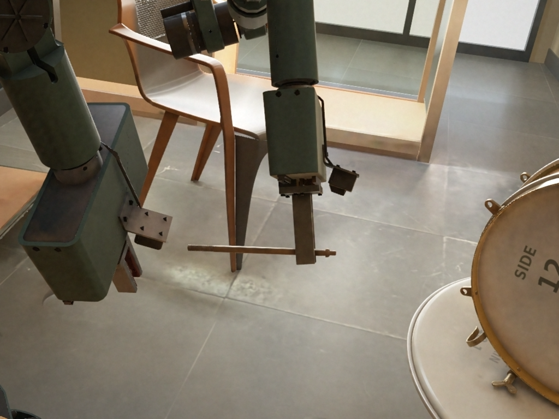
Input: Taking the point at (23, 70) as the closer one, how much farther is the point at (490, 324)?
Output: 44.4 centimeters
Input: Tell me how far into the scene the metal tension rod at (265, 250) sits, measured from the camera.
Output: 63.3 centimeters
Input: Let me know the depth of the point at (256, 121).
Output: 176.2 centimeters
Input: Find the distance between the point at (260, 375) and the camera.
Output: 150.6 centimeters
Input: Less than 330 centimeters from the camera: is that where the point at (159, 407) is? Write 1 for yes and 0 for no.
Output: 1
